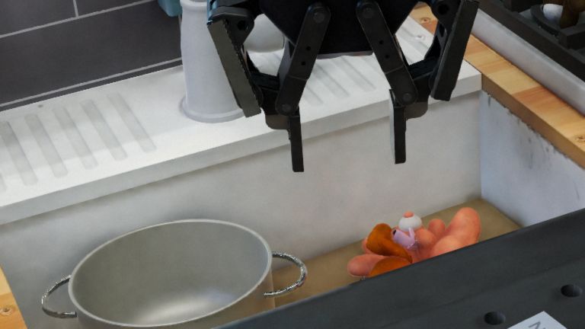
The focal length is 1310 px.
In terms of distance to the camera, between point <555, 309> and the grey pot located at <148, 279> the larger belongs to the grey pot located at <148, 279>.
Relative to the camera, point <468, 290> sits at a depth of 402 millimetres.
The photo places point <512, 295> at a depth of 377 millimetres.
The segment joining the grey pot located at <148, 279> and point <251, 310> has a length of 110 millimetres.
Of point <329, 273> and point <251, 310>, the one nearer the lens is point <251, 310>.
The estimated distance from point <329, 273> to point <94, 267> is 153 millimetres.
The Euclidean distance from point <468, 290> to point <137, 22> measures 499 millimetres.
In this image, the depth of point <94, 267> is roughly 777 millimetres.
